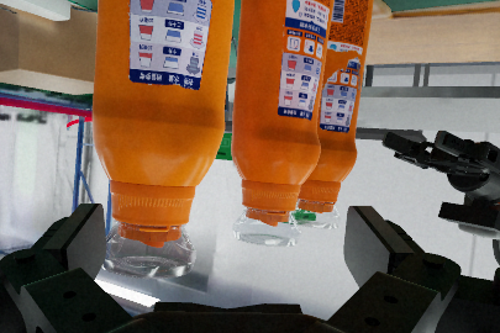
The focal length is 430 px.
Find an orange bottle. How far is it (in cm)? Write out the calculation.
Position in the image: (152, 121)
Edge pixels: (95, 74), (226, 81)
Size in the image = √((226 − 95)² + (81 − 74)²) = 131 px
Actual size ≈ 8.1 cm
Distance from the camera = focal length × actual size ÷ size in the image = 430 × 8.1 ÷ 131 = 26.6 cm
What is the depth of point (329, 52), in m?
0.49
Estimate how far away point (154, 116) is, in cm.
24.5
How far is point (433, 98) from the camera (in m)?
1.42
